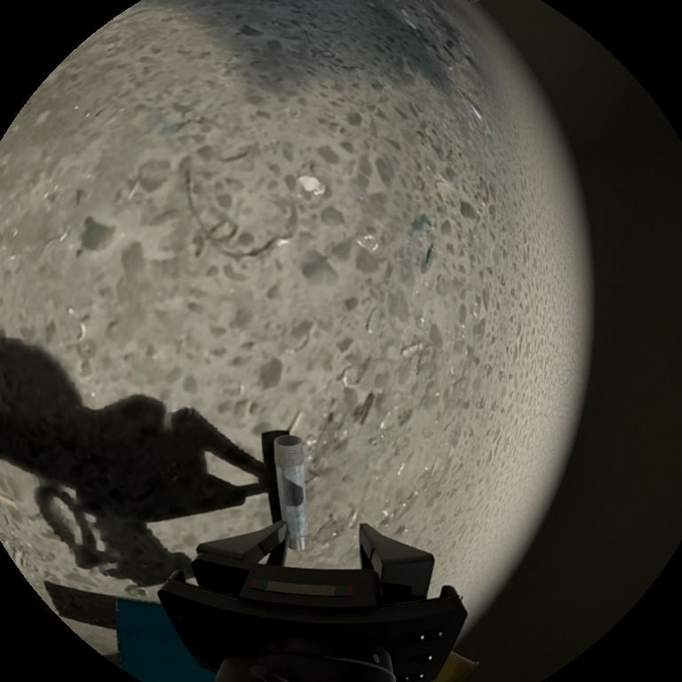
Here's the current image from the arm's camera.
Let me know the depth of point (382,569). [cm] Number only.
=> 7.4
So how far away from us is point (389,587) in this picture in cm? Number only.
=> 7.3
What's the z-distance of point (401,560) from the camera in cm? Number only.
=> 7.6
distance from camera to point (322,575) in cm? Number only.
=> 6.9
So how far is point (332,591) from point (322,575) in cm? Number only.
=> 1.0
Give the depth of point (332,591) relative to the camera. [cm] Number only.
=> 6.0
